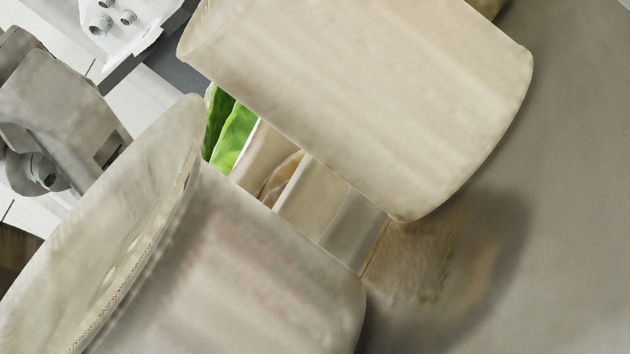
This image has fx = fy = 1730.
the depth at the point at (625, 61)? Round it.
Roughly 0.77 meters.
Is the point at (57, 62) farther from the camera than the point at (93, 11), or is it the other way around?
My answer is the point at (93, 11).
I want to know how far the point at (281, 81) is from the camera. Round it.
Its depth is about 0.82 meters.
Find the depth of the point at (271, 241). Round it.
It's about 0.82 meters away.
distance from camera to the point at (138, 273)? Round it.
About 0.77 meters from the camera.
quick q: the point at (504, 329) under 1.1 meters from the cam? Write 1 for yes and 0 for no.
1
